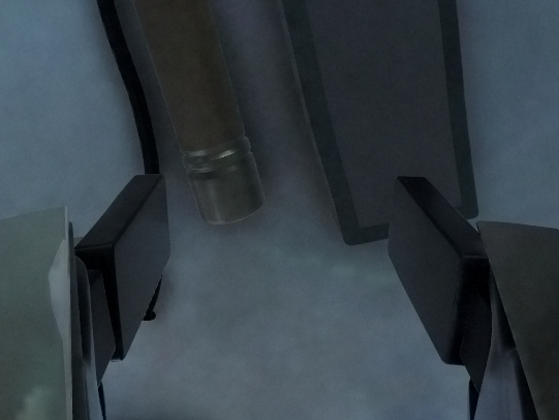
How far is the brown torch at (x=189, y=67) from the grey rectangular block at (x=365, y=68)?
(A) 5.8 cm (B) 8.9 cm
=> (A)
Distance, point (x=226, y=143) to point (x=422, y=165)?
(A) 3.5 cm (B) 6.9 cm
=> (B)
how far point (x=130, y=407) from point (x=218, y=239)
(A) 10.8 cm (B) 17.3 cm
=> (A)
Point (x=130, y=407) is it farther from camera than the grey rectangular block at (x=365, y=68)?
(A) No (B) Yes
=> (B)
